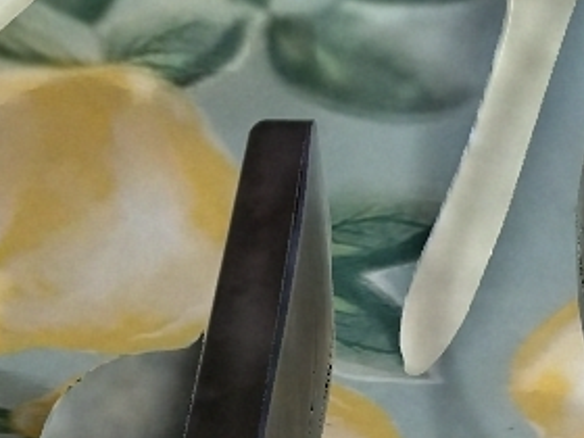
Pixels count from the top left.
Which has more distance from the camera: the surface at (203, 142) or the surface at (403, 315)? The surface at (403, 315)
How far does the surface at (203, 142) sit from the surface at (276, 251)? Roughly is fine. 0.06 m
I'd like to know which is nearer the camera: the surface at (459, 284) or the surface at (99, 19). The surface at (99, 19)
closer to camera: the surface at (424, 163) or the surface at (276, 251)? The surface at (276, 251)
How long would a straight line from the surface at (459, 284) to the surface at (99, 19) be? Roughly is fine. 0.08 m
Give me the depth of the surface at (572, 138). Roughly is fine. 0.13 m
I'm wondering how far the surface at (572, 138) is from the surface at (403, 315). Roughly is fine. 0.05 m
